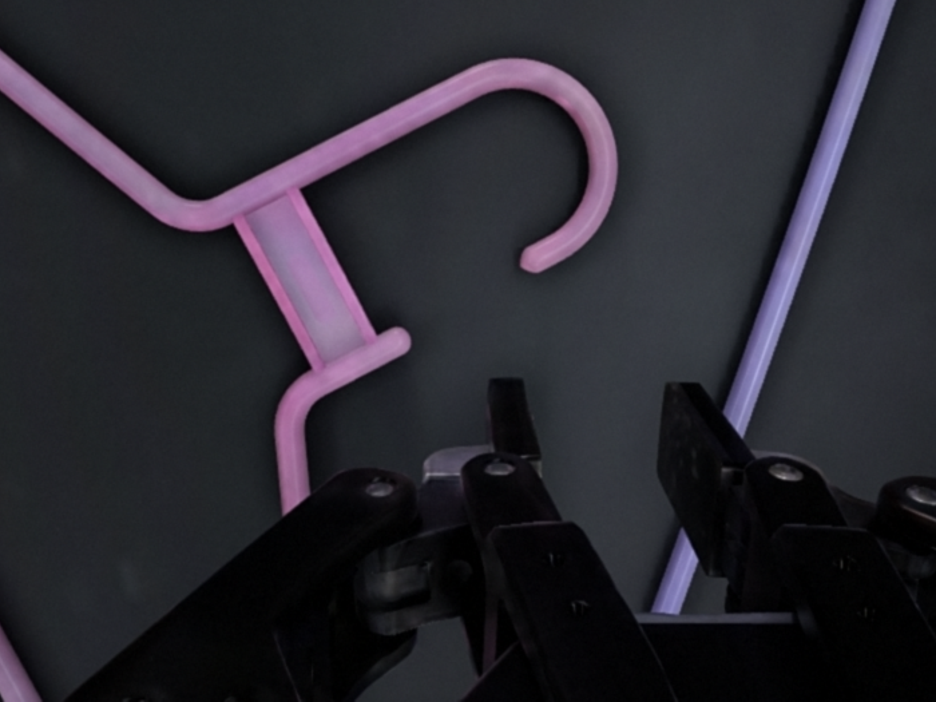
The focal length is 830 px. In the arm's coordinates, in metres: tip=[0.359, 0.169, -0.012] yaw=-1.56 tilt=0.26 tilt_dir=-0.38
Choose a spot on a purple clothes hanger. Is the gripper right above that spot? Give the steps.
Purple clothes hanger: pixel (746, 389)
Spot straight below the gripper: (542, 385)
Error right in the image ~ 0.053 m
Error up in the image ~ 0.000 m
Image right, in the arm's axes = (cos(yaw), sin(yaw)) = (cos(-1.56), sin(-1.56)) = (0.011, -1.000)
Image up, in the arm's axes = (-sin(yaw), cos(yaw)) = (1.000, 0.011)
Move = error right * image right + error up * image up = 0.053 * (0.011, -1.000) + 0.000 * (1.000, 0.011) = (0.001, -0.053) m
Target = tip + move = (0.359, 0.169) + (0.001, -0.053) = (0.360, 0.116) m
Length of the move = sqrt(0.001**2 + (-0.053)**2) = 0.053 m
Lined up (within 0.02 m)? 0.053 >= 0.02, so no
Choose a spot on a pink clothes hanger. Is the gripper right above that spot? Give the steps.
Pink clothes hanger: pixel (269, 214)
Spot straight below the gripper: (542, 385)
Error right in the image ~ -0.071 m
Error up in the image ~ 0.044 m
Image right, in the arm's axes = (cos(yaw), sin(yaw)) = (cos(-1.56), sin(-1.56)) = (0.011, -1.000)
Image up, in the arm's axes = (-sin(yaw), cos(yaw)) = (1.000, 0.011)
Move = error right * image right + error up * image up = -0.071 * (0.011, -1.000) + 0.044 * (1.000, 0.011) = (0.043, 0.071) m
Target = tip + move = (0.359, 0.169) + (0.043, 0.071) = (0.402, 0.240) m
Length of the move = sqrt(0.043**2 + 0.071**2) = 0.083 m
Lined up (within 0.02 m)? 0.083 >= 0.02, so no
